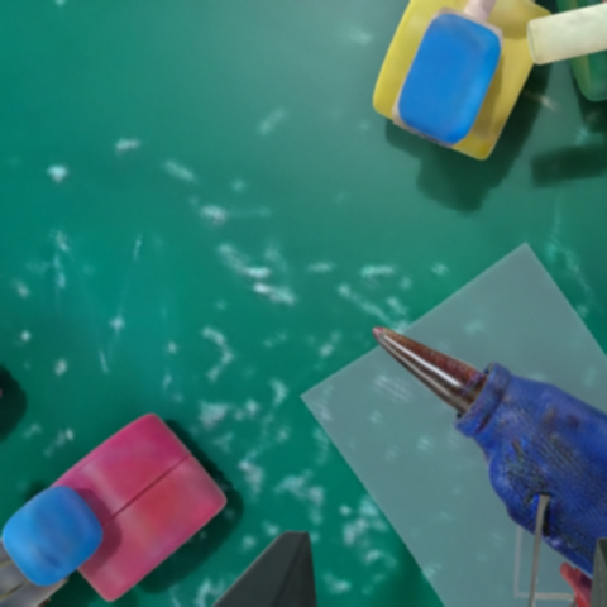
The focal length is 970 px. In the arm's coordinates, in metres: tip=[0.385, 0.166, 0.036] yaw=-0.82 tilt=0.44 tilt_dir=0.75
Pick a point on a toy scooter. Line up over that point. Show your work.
Toy scooter: pixel (152, 502)
Spot straight below the gripper: (459, 413)
Gap right in the picture ≈ -0.061 m
Gap up in the picture ≈ -0.017 m
Picture right, in the arm's axes = (cos(yaw), sin(yaw)) = (cos(-0.82), sin(-0.82)) = (0.682, -0.731)
Picture up, in the arm's axes = (-sin(yaw), cos(yaw)) = (0.731, 0.682)
Move = gap right · picture right + gap up · picture up = -0.061 · (0.682, -0.731) + (-0.017) · (0.731, 0.682) = (-0.054, 0.033) m
Target = tip + move = (0.385, 0.166) + (-0.054, 0.033) = (0.331, 0.199) m
Distance to move = √((-0.054)² + 0.033²) = 0.063 m
Already lined up (within 0.02 m)? 0.063 ≥ 0.02, so no
